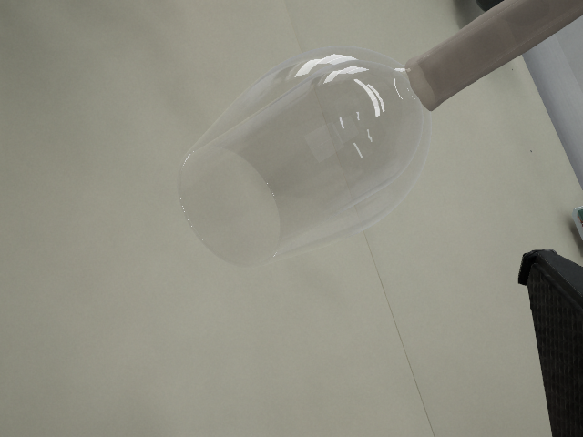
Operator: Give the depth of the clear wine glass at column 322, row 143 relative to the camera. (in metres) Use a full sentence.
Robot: The camera is separated from the clear wine glass at column 322, row 143 by 0.211 metres.
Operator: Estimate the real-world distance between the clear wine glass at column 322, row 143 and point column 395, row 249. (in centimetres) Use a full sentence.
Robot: The real-world distance between the clear wine glass at column 322, row 143 and point column 395, row 249 is approximately 16.0 centimetres.
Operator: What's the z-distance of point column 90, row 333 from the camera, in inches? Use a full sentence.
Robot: From where the picture was taken, point column 90, row 333 is about 8.2 inches away.
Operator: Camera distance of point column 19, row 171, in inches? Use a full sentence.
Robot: Along the camera's viewing axis, point column 19, row 171 is 8.4 inches out.
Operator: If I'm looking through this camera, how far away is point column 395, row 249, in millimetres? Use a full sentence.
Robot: The estimated depth of point column 395, row 249 from the camera is 358 millimetres.
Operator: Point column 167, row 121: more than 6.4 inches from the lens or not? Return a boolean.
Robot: True
